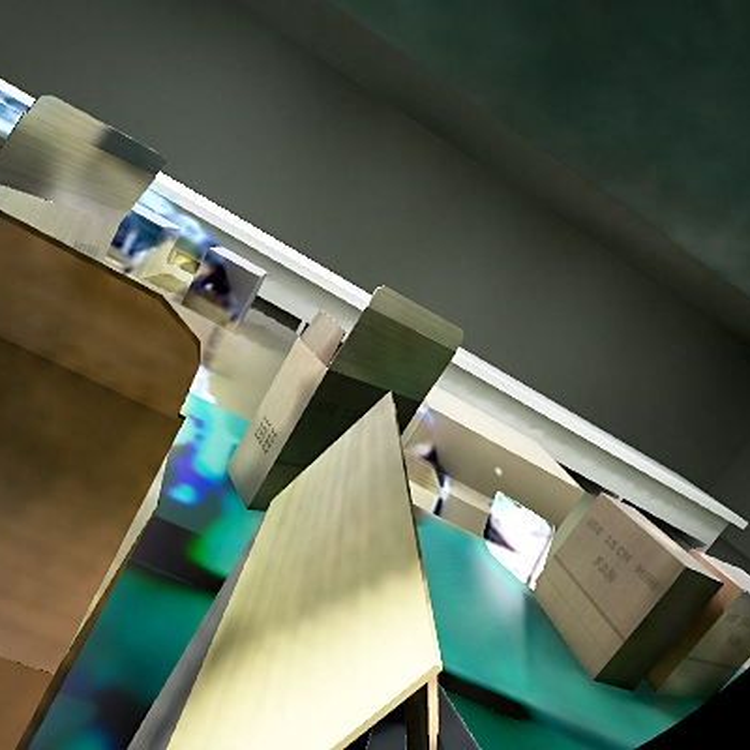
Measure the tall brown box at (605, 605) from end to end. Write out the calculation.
Real span ≈ 24.7 cm
Edges: (570, 648), (666, 534)
Span in pixels = sqrt((666 - 570)^2 + (648 - 534)^2) = 149 px
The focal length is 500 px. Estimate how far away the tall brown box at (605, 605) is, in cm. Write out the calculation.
Distance = focal length * real span / span in pixels = 500 * 24.7 / 149 = 82.9 cm
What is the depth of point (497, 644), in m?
0.717
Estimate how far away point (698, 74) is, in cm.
26.3
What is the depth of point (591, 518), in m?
0.891
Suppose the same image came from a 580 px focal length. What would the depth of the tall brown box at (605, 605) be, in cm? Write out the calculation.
Distance = focal length * real span / span in pixels = 580 * 24.7 / 149 = 96.1 cm
